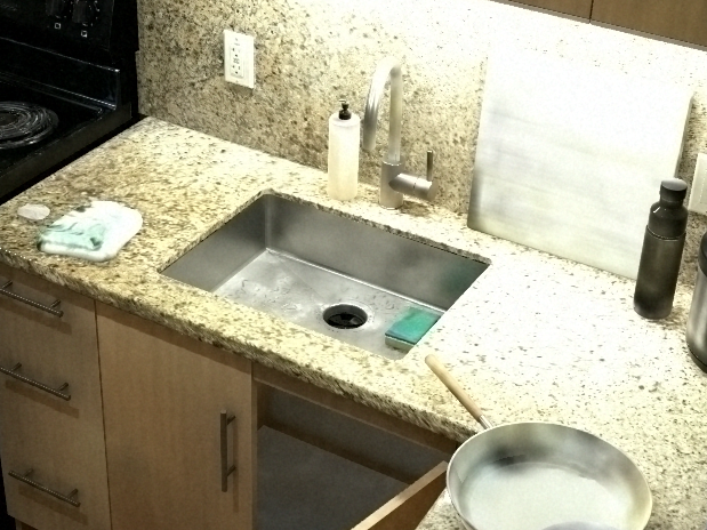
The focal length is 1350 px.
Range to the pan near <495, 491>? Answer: 2.03 m
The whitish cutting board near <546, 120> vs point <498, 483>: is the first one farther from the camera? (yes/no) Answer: Yes
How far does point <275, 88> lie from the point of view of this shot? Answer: 2.83 m
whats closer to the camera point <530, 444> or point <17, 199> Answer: Point <530, 444>
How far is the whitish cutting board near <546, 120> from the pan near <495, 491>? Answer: 0.78 m
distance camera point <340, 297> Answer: 2.75 m
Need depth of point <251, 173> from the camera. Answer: 2.84 m
